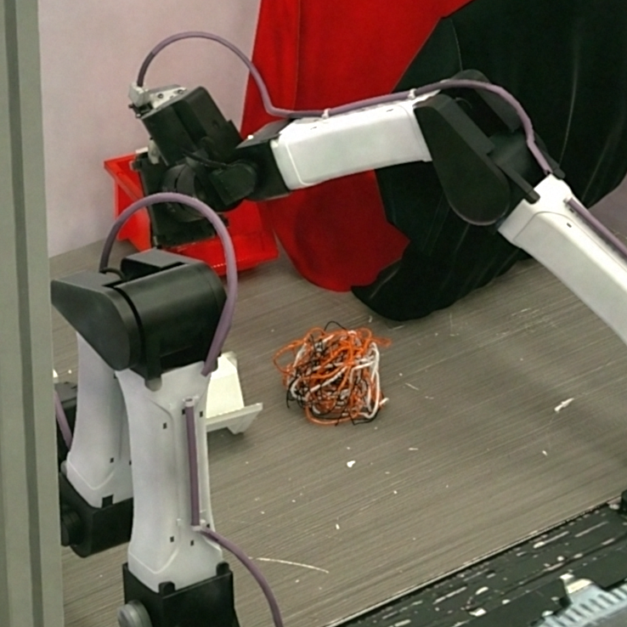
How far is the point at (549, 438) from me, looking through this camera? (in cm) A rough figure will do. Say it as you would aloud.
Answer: Two hundred ninety centimetres
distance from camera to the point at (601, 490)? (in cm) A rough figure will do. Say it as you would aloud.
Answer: Two hundred eighty-two centimetres
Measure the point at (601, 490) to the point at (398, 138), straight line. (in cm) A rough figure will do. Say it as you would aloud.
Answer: Thirty-eight centimetres
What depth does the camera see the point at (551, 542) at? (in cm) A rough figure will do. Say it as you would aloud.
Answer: Two hundred seventy-four centimetres
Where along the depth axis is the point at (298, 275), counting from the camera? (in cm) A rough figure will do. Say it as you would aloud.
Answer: Three hundred seventeen centimetres
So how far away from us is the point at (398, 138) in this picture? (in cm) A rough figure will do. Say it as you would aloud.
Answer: Two hundred eighty centimetres
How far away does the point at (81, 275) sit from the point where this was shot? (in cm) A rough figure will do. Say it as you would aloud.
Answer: Two hundred thirty-six centimetres
